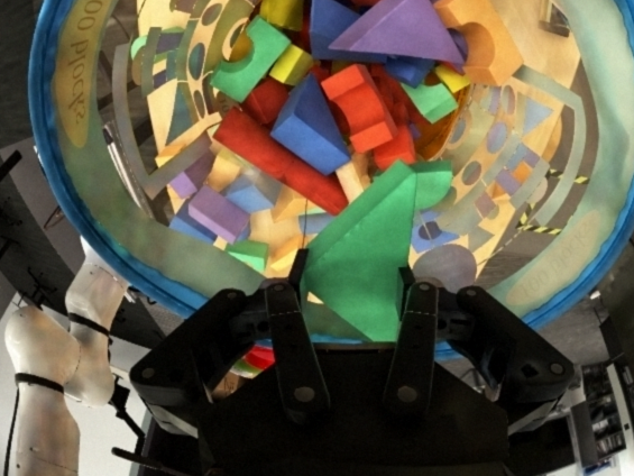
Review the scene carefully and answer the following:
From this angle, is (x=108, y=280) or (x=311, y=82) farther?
(x=108, y=280)

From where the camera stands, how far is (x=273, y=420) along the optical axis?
68mm

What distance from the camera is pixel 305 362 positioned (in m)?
0.079

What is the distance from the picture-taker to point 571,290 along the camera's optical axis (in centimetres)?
14.7

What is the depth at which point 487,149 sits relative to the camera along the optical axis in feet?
0.856

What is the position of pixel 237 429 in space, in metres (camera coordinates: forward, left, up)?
(0.066, 0.021, -0.049)

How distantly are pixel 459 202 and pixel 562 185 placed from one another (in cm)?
11.3

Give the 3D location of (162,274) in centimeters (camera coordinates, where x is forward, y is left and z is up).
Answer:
(16.2, 9.0, -2.2)

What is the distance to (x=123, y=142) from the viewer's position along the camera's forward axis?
0.159 metres

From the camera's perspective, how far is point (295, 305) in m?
0.110

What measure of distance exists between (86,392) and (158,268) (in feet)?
1.559

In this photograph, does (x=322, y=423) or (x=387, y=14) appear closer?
(x=322, y=423)

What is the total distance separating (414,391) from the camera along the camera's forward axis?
66mm

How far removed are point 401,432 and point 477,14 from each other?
24.4cm

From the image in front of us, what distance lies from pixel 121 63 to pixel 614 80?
0.267 m

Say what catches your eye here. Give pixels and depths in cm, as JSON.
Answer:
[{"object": "red arch", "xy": [368, 107], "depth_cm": 26.2}, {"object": "orange arch", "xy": [457, 14], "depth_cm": 15.3}, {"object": "purple triangle block", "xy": [395, 34], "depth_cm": 16.6}, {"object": "green arch", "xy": [267, 47], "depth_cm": 22.9}, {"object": "yellow block", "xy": [287, 6], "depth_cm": 22.2}, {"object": "green triangle block", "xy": [360, 248], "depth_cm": 13.5}]

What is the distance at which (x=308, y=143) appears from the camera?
0.265 metres

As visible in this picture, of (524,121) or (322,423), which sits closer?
(322,423)
